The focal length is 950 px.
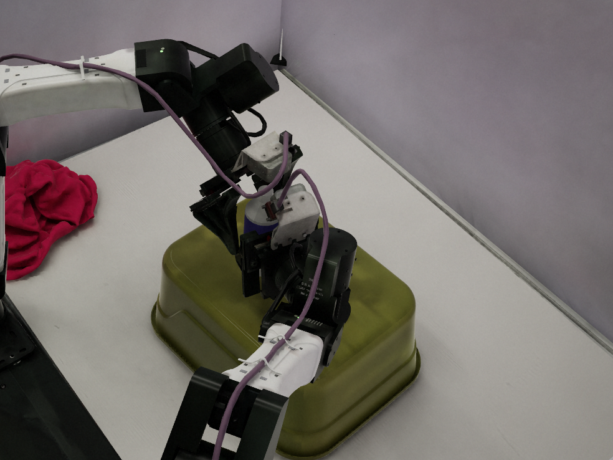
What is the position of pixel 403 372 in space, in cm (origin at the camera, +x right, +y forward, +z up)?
(14.3, 140.1, -21.0)

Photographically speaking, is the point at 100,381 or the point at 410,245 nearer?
the point at 100,381

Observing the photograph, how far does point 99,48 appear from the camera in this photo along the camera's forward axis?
1.670 meters

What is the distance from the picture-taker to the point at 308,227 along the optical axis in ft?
3.879

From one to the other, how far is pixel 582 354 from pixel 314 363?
0.617 m

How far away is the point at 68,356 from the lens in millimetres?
1434

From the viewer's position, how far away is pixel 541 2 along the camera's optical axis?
4.397 ft

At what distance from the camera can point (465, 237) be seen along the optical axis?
1651 mm

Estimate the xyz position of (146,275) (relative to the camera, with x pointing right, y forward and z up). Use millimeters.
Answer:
(-262, 1552, -75)

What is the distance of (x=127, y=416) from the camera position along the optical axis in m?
1.368

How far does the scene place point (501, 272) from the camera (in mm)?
1598

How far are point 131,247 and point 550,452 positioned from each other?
0.745 metres

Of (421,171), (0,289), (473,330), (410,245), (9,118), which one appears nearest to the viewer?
(9,118)

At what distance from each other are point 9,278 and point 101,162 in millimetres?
307

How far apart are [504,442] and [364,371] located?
0.794 ft

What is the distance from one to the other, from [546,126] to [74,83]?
0.711m

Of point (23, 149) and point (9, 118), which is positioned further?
point (23, 149)

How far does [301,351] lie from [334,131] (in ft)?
2.888

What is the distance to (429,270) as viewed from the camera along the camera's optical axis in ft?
5.227

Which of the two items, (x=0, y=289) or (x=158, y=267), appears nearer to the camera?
(x=0, y=289)

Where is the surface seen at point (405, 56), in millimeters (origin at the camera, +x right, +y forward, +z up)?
(171, 1639, 300)

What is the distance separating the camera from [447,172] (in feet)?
5.522

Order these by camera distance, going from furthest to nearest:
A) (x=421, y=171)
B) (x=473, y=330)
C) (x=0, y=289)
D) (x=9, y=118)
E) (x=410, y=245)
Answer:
(x=421, y=171)
(x=410, y=245)
(x=473, y=330)
(x=0, y=289)
(x=9, y=118)
